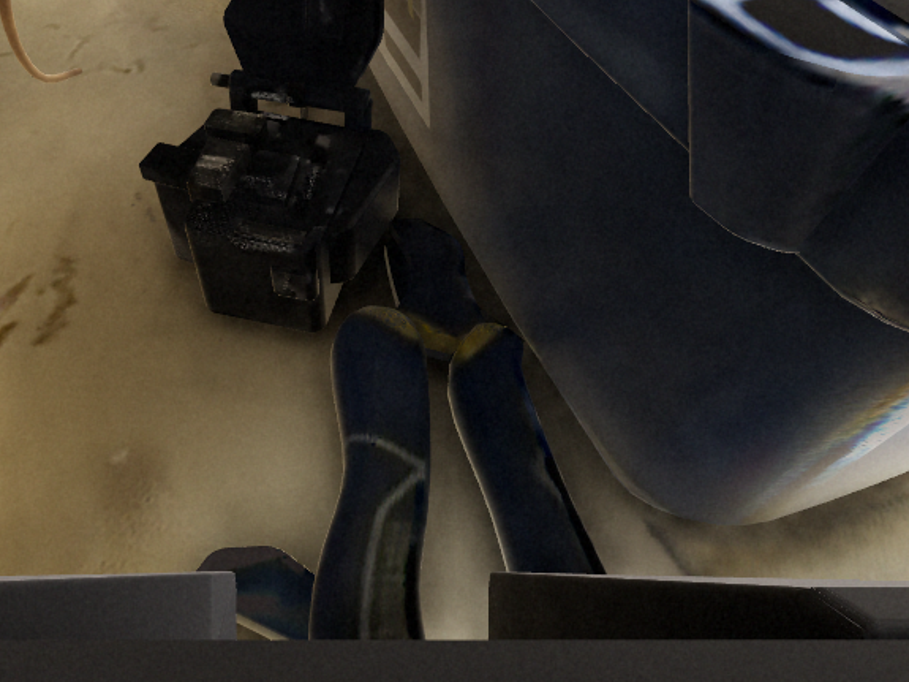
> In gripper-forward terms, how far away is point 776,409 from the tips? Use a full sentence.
The gripper's remaining advance to be level with point 776,409 is 20 mm.
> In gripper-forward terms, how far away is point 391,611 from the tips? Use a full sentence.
The gripper's remaining advance to be level with point 391,611 is 32 mm.
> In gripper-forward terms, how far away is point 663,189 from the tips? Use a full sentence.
The gripper's remaining advance to be level with point 663,189 is 19 mm.
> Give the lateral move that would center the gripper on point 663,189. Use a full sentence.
For the fingers to line up with point 663,189, the hand should shift 48 mm to the right.
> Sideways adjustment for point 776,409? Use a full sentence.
The lateral shift required before the jaws line up with point 776,409 is 68 mm to the right.
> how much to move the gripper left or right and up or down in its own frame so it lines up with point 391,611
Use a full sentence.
The in-plane displacement from the gripper axis to point 391,611 amounts to 5 mm to the right and 13 mm down.
